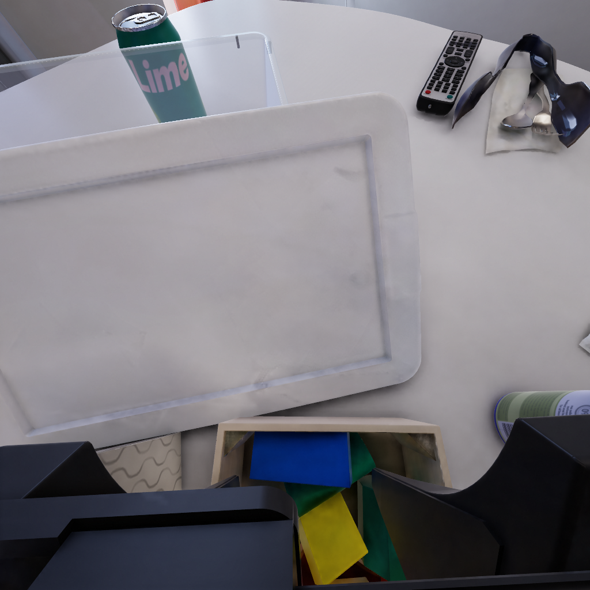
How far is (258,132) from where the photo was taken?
5.59 inches

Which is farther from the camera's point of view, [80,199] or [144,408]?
[144,408]

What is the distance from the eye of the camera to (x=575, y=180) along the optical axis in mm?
288

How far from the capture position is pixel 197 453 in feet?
0.622

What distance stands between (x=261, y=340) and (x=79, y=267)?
0.130 meters

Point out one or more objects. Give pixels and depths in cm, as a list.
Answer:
- spoon [524, 123]: 32.4 cm
- yellow cube [337, 545]: 13.2 cm
- remote control [434, 102]: 32.8 cm
- fork [541, 117]: 32.6 cm

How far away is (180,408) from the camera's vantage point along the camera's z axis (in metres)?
0.180

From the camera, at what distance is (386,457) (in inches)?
7.09

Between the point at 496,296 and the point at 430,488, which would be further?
the point at 496,296

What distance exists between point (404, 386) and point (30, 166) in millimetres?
297

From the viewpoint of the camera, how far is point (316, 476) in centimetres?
13.3

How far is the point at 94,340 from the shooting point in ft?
0.552

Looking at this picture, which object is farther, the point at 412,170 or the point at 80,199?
the point at 412,170

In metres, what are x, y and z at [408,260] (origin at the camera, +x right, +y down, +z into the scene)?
(0.081, -0.025, 0.170)

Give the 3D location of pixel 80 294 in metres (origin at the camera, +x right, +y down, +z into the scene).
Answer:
(-0.145, 0.000, 0.160)

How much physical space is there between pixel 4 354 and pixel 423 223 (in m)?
0.386

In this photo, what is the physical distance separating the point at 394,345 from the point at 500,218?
8.61 inches

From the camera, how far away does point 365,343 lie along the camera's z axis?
0.615 ft
